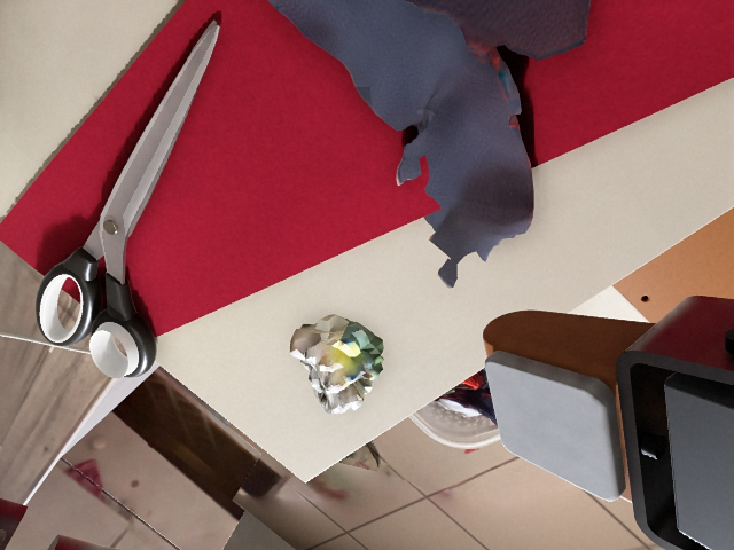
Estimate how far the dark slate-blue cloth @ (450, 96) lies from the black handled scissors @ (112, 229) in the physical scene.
197 millimetres
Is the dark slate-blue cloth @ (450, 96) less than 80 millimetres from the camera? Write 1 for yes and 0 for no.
0
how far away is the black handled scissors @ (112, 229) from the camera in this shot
255 millimetres
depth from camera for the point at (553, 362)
77 millimetres
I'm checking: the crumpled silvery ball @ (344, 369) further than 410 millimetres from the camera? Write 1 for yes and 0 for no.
0
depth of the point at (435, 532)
1675 millimetres
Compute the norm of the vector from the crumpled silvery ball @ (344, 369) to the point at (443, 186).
107 millimetres
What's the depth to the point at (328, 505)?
1809 millimetres
